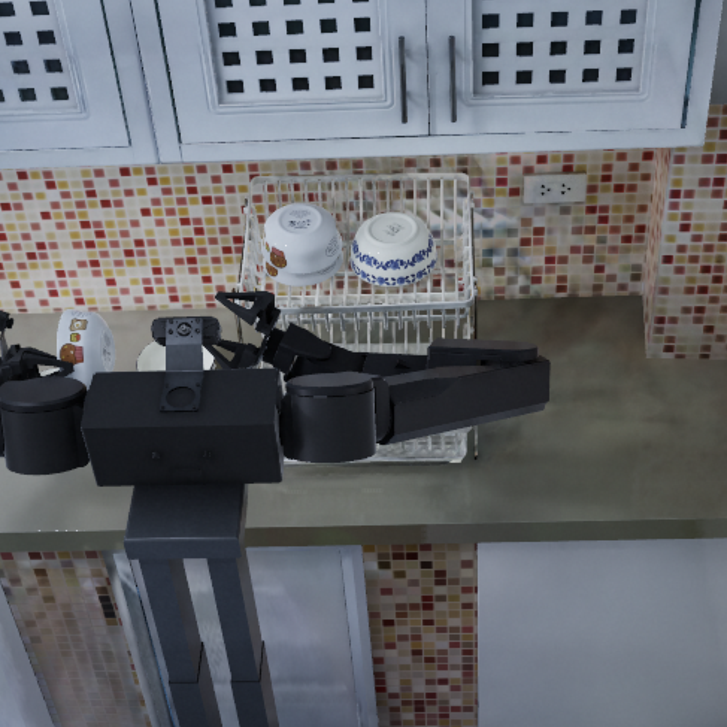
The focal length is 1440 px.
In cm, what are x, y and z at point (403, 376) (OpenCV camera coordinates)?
(5.8, 1.9, 207.6)

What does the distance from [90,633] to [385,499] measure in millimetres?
686

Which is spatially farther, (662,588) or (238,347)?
(662,588)

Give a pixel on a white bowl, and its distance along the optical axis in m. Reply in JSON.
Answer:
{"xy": [300, 251], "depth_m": 2.448}

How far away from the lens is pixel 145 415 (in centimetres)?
193.1

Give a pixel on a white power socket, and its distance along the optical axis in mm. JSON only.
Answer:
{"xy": [551, 191], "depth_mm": 2772}

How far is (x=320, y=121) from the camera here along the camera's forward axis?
229.4cm

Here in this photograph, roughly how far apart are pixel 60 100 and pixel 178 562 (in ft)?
2.534

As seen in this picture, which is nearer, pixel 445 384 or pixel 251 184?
pixel 445 384

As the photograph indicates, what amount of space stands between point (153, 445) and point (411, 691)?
47.72 inches

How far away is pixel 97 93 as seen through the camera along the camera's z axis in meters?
2.267

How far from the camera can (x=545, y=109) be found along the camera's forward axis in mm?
2271

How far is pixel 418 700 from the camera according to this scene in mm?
2966

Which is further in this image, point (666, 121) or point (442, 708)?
point (442, 708)

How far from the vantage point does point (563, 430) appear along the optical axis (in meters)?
2.694

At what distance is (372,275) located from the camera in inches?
97.44

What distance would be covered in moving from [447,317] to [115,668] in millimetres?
1063

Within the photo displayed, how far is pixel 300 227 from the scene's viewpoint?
2.465 metres

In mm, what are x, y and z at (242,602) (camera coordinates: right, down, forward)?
(-170, 336, 2029)
